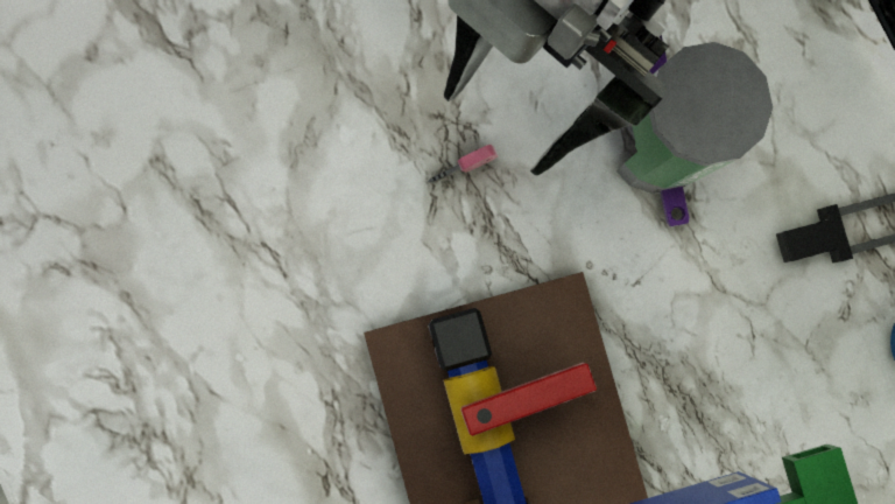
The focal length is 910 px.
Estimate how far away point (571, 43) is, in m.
0.319
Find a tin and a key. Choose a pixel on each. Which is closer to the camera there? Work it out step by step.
Tin: at (718, 116), depth ~ 52.9 cm
Key: at (476, 159), depth ~ 61.8 cm
Comparison: 52.9 < 61.8
Closer: tin
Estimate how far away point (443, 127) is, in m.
0.645
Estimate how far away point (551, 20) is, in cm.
33.4
